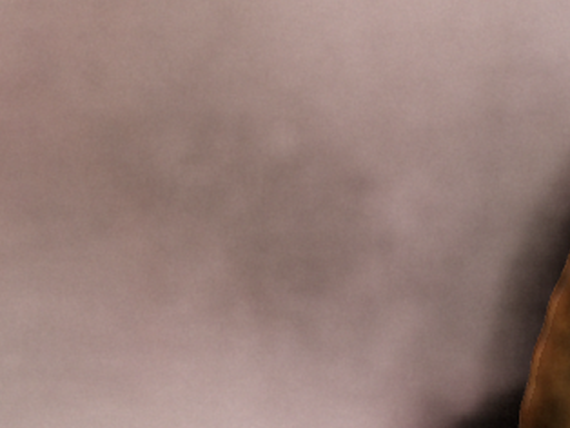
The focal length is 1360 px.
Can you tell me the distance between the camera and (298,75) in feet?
0.466

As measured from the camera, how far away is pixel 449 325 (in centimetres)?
14.8

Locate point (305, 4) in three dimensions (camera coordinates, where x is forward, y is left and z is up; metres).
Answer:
(0.141, -0.002, 0.021)

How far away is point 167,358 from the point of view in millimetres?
149

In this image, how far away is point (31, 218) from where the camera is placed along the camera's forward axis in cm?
14.5

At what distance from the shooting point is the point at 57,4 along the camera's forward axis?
14.0cm

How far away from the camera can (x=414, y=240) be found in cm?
14.6

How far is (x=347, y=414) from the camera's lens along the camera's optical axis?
151 millimetres

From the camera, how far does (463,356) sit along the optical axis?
14.9 centimetres

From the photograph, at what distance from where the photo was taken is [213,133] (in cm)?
14.3
